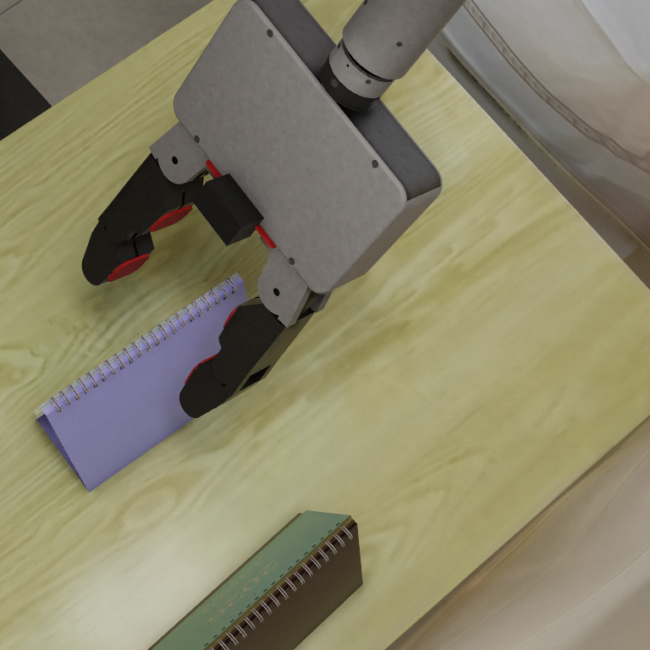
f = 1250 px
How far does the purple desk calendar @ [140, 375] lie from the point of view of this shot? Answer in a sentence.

The camera is 1.024 m from the purple desk calendar @ [140, 375].

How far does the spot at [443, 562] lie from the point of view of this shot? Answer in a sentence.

The camera is 1.136 m from the spot at [443, 562].

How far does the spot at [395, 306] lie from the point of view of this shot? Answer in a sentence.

The camera is 1.205 m from the spot at [395, 306].

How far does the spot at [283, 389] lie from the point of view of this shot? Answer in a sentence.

The camera is 1.167 m from the spot at [283, 389].

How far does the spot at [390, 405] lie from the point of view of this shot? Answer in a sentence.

The camera is 1.174 m from the spot at [390, 405].

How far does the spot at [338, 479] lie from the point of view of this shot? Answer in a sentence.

The camera is 1.148 m from the spot at [338, 479].

